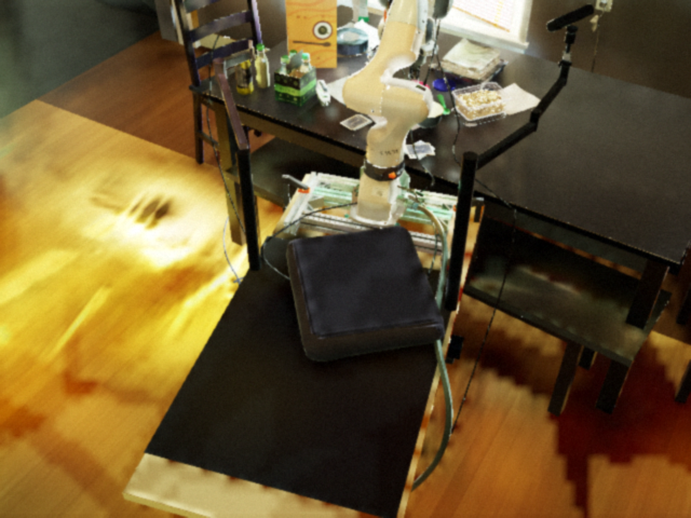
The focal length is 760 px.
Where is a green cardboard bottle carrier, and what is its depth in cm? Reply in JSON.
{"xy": [296, 89], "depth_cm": 273.4}
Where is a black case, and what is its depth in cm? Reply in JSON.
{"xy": [379, 305], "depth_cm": 190.4}
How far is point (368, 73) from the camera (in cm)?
203.8
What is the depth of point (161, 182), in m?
3.678
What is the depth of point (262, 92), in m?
2.858
